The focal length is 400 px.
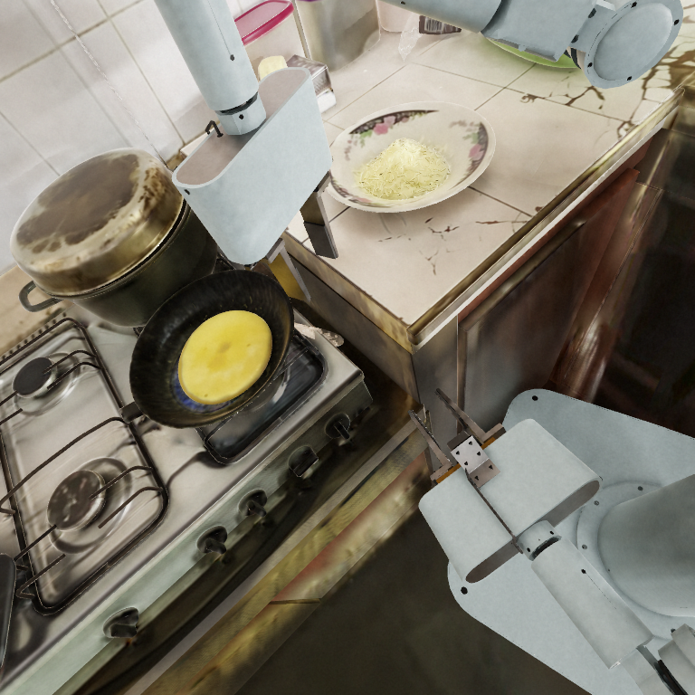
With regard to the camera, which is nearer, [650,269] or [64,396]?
[64,396]

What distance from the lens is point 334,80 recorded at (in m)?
0.735

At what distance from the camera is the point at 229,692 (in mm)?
919

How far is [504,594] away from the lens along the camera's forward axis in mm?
736

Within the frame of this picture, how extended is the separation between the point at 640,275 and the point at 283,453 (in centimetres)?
76.4

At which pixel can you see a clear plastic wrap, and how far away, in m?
(406, 43), 0.715 m

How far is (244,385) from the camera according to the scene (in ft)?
1.620

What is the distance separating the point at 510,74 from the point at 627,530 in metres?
0.735

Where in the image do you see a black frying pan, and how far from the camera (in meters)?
(156, 342), 0.552 meters

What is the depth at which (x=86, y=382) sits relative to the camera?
632 mm

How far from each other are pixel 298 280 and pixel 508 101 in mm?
442

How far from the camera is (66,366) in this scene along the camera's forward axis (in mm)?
655

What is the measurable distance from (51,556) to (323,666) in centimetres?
83.2

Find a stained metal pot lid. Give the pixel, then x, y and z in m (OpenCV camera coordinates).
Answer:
[55,242], at (-0.362, -0.130, 0.491)

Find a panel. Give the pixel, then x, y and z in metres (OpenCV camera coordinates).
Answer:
(491, 353), at (0.234, 0.010, 0.642)

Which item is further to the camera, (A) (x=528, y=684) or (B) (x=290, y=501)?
(A) (x=528, y=684)

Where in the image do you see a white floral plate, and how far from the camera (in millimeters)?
(467, 152), 512 millimeters

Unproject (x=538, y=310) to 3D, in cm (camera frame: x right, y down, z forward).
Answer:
(32.6, -6.3, 67.5)

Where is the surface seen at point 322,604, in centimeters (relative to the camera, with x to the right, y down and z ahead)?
(-6.9, 71.2, 109.4)

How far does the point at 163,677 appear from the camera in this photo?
0.566 metres

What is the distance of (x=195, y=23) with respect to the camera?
0.244 m

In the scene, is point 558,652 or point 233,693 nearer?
point 558,652
